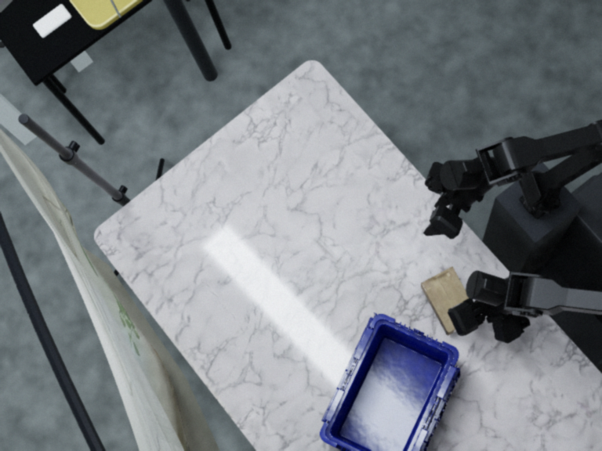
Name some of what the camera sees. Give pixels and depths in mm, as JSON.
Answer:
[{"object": "blue storage crate", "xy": [387, 403], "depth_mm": 2241}]

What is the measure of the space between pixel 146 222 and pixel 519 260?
3.080 ft

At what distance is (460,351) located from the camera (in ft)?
7.414

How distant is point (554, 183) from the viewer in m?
2.150

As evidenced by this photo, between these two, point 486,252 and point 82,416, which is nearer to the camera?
point 82,416

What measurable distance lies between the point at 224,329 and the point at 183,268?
0.177 m

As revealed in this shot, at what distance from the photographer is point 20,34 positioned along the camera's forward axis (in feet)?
8.997

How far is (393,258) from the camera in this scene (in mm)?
2328

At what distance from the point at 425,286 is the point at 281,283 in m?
0.336

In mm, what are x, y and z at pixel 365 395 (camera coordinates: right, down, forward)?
(145, 382, 2250)

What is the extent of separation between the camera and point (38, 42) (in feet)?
8.957

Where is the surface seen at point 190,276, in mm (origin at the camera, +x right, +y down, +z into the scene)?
(-259, 121, 2368)

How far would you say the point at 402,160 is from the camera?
238.5cm

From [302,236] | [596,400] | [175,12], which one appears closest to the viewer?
[596,400]

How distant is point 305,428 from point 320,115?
0.746 m

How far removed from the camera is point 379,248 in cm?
233.7

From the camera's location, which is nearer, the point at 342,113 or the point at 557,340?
the point at 557,340

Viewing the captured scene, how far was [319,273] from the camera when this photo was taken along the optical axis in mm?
2338
